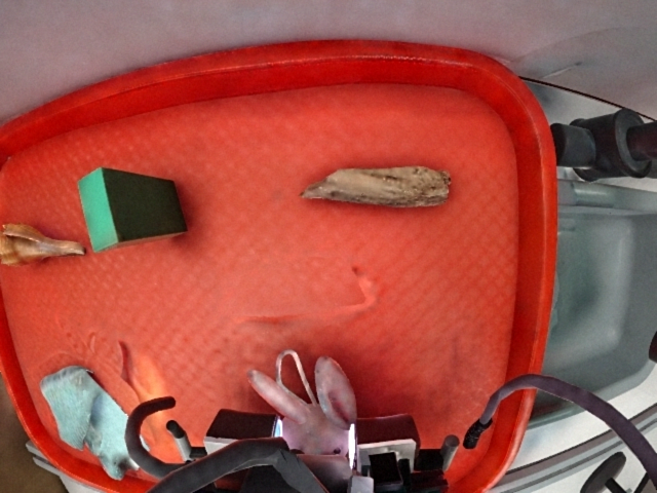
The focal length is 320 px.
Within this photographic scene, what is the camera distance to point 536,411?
177 mm

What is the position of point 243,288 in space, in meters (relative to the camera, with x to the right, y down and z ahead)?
(-0.044, 0.021, 0.158)

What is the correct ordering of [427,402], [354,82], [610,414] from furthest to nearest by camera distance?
1. [427,402]
2. [354,82]
3. [610,414]

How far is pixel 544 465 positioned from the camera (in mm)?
178

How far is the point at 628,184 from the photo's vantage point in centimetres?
15.9

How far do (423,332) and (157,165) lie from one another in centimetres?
17.0

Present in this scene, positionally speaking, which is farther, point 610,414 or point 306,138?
point 306,138

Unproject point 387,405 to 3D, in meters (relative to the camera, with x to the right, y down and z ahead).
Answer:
(0.034, 0.092, 0.166)

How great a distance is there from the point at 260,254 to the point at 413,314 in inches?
3.36

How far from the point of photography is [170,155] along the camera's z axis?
15.0 cm

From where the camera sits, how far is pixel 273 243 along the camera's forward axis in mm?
155

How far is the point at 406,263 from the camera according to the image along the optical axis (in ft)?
0.515

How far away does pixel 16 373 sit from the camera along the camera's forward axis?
161 mm

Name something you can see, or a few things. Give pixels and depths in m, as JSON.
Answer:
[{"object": "shell", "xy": [31, 250], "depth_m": 0.138}, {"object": "pink plush bunny", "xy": [335, 417], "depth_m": 0.128}, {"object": "teal cloth", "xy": [68, 404], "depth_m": 0.149}, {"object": "green block", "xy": [120, 210], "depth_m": 0.098}]

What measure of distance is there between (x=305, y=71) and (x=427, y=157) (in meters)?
0.075

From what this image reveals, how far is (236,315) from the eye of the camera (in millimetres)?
159
